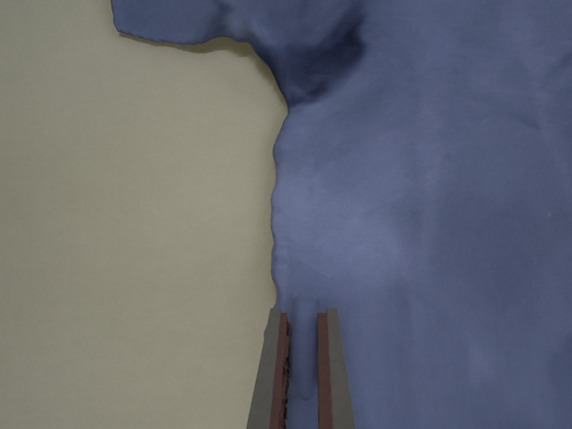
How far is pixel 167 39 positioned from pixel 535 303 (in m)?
0.193

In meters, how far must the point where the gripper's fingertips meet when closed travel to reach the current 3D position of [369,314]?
0.031

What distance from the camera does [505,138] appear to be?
0.181 m

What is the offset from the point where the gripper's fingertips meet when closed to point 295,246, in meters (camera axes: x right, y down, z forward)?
(-0.002, -0.028, 0.026)

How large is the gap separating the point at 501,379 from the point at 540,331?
0.024 m

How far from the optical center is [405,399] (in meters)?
0.166

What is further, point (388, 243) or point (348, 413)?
point (388, 243)

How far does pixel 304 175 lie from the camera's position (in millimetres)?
188

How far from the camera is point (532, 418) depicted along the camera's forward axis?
166 mm

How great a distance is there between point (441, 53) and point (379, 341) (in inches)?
4.75

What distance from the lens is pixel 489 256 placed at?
175mm

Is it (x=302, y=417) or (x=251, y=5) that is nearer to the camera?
(x=302, y=417)

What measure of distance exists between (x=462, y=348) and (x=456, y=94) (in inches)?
4.02

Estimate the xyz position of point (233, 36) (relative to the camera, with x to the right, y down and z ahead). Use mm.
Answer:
(-23, -78, 201)

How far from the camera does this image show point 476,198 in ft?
0.587

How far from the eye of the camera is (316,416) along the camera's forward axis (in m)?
0.159

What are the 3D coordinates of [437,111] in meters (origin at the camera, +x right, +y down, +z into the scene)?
(0.063, -0.043, 0.186)

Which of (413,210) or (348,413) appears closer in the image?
(348,413)

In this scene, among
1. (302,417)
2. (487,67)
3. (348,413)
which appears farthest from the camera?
(487,67)

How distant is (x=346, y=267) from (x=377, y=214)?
0.083 ft

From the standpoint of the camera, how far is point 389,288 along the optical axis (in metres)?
0.174

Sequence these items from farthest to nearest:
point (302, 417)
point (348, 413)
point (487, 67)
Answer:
1. point (487, 67)
2. point (302, 417)
3. point (348, 413)

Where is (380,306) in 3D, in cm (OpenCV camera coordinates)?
(3.6, 3.5, 17.2)

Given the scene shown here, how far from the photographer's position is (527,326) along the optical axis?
0.172 metres

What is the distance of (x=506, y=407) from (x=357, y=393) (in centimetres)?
5.7

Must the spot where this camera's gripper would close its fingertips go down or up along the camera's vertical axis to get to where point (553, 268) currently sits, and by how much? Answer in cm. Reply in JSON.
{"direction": "up", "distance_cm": 1.9}

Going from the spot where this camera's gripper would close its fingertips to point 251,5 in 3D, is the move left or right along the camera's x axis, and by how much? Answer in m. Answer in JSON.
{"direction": "left", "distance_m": 0.020}
